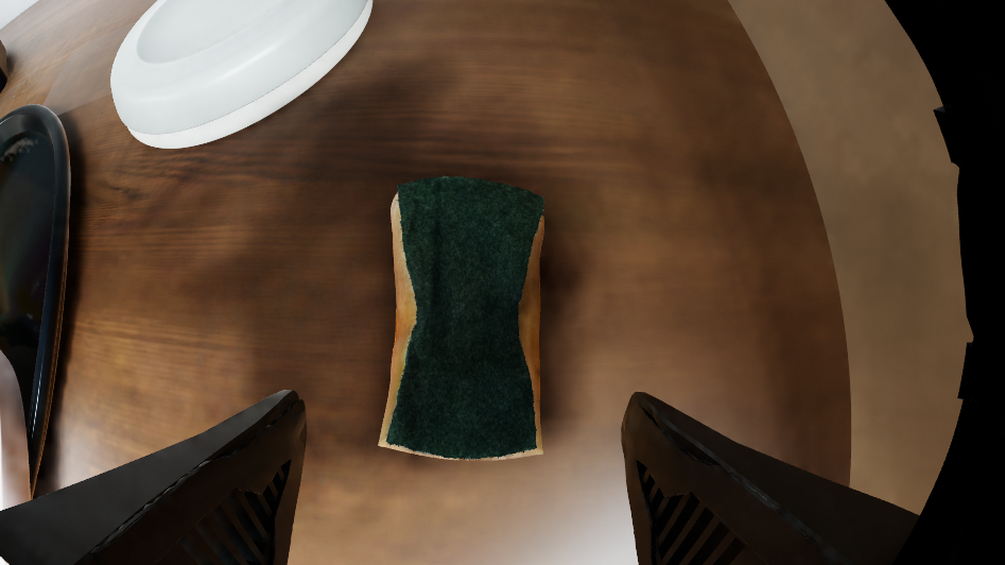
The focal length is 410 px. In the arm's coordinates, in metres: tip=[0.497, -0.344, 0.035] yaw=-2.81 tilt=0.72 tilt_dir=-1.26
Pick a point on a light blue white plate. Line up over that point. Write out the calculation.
Light blue white plate: pixel (264, 12)
Going straight down, the gripper lands at: (464, 412)
Error right in the picture ≈ -0.105 m
Error up in the picture ≈ 0.186 m
Picture right, in the arm's axes = (cos(yaw), sin(yaw)) = (cos(-2.81), sin(-2.81)) = (-0.946, -0.326)
Picture up, in the arm's axes = (-sin(yaw), cos(yaw)) = (0.326, -0.946)
Move = error right * picture right + error up * picture up = -0.105 * (-0.946, -0.326) + 0.186 * (0.326, -0.946) = (0.160, -0.142) m
New position = tip + move = (0.497, -0.344) + (0.160, -0.142) = (0.657, -0.486) m
Distance to move = sqrt(0.160^2 + (-0.142)^2) = 0.214 m
Lined up before the move (within 0.02 m)? 0.214 >= 0.02, so no
